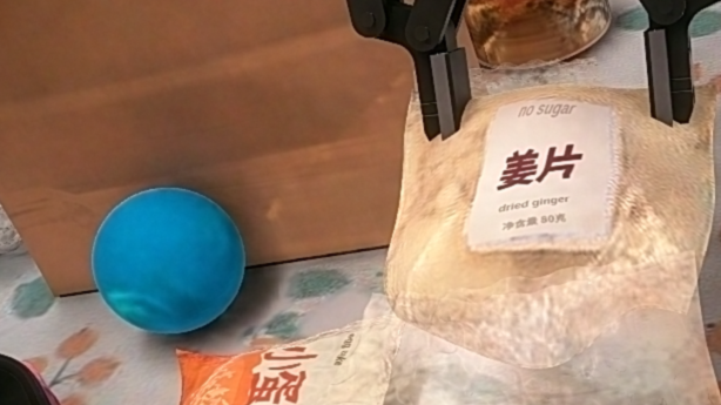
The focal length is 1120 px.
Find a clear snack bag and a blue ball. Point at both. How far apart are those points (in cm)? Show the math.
Clear snack bag: pixel (516, 203), depth ≈ 32.8 cm
Blue ball: pixel (160, 263), depth ≈ 45.5 cm
Gap in the image plane ≈ 14.7 cm
Depth gap = 45.5 - 32.8 = 12.7 cm
Distance = √(gap in the image plane² + depth gap²) = √(14.7² + 12.7²) = 19.4 cm
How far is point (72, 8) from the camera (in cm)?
44.5
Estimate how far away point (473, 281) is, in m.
0.32
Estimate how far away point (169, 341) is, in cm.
49.5
